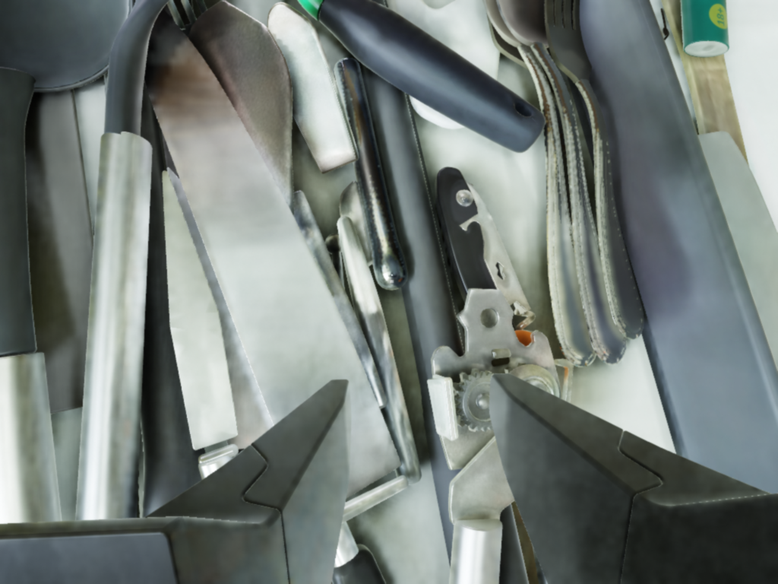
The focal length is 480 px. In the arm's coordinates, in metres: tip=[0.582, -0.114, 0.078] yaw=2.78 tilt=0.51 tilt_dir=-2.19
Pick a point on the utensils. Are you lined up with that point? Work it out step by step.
Utensils: at (308, 351)
Where the gripper would land: (376, 393)
Error right in the picture ≈ -0.026 m
Error up in the picture ≈ 0.017 m
Picture right, in the arm's axes = (cos(yaw), sin(yaw)) = (cos(2.78), sin(2.78)) = (-0.935, 0.354)
Picture up, in the arm's axes = (-sin(yaw), cos(yaw)) = (-0.354, -0.935)
Move = error right × picture right + error up × picture up = -0.026 × (-0.935, 0.354) + 0.017 × (-0.354, -0.935) = (0.018, -0.025) m
Goal = tip + move = (0.582, -0.114) + (0.018, -0.025) = (0.600, -0.139) m
Length of the move = √(0.018² + (-0.025)²) = 0.031 m
Lined up (within 0.02 m)? 0.031 ≥ 0.02, so no
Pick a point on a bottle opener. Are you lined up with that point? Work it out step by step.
Bottle opener: at (463, 204)
Where the gripper would land: (376, 393)
Error right in the picture ≈ 0.040 m
Error up in the picture ≈ 0.078 m
Picture right, in the arm's axes = (cos(yaw), sin(yaw)) = (cos(2.78), sin(2.78)) = (-0.935, 0.354)
Picture up, in the arm's axes = (-sin(yaw), cos(yaw)) = (-0.354, -0.935)
Move = error right × picture right + error up × picture up = 0.040 × (-0.935, 0.354) + 0.078 × (-0.354, -0.935) = (-0.065, -0.059) m
Goal = tip + move = (0.582, -0.114) + (-0.065, -0.059) = (0.517, -0.173) m
Length of the move = √((-0.065)² + (-0.059)²) = 0.088 m
Lined up (within 0.02 m)? 0.088 ≥ 0.02, so no
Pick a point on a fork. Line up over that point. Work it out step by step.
Fork: at (618, 292)
Where the gripper would land: (376, 393)
Error right in the picture ≈ 0.111 m
Error up in the picture ≈ 0.040 m
Picture right, in the arm's axes = (cos(yaw), sin(yaw)) = (cos(2.78), sin(2.78)) = (-0.935, 0.354)
Picture up, in the arm's axes = (-sin(yaw), cos(yaw)) = (-0.354, -0.935)
Move = error right × picture right + error up × picture up = 0.111 × (-0.935, 0.354) + 0.040 × (-0.354, -0.935) = (-0.118, 0.002) m
Goal = tip + move = (0.582, -0.114) + (-0.118, 0.002) = (0.464, -0.112) m
Length of the move = √((-0.118)² + 0.002²) = 0.118 m
Already lined up (within 0.02 m)? 0.118 ≥ 0.02, so no
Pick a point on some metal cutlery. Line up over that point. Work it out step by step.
Metal cutlery: at (569, 309)
Where the gripper would land: (376, 393)
Error right in the picture ≈ 0.084 m
Error up in the picture ≈ 0.032 m
Picture right, in the arm's axes = (cos(yaw), sin(yaw)) = (cos(2.78), sin(2.78)) = (-0.935, 0.354)
Picture up, in the arm's axes = (-sin(yaw), cos(yaw)) = (-0.354, -0.935)
Move = error right × picture right + error up × picture up = 0.084 × (-0.935, 0.354) + 0.032 × (-0.354, -0.935) = (-0.090, 0.000) m
Goal = tip + move = (0.582, -0.114) + (-0.090, 0.000) = (0.492, -0.114) m
Length of the move = √((-0.090)² + 0.000²) = 0.090 m
Already lined up (within 0.02 m)? 0.090 ≥ 0.02, so no
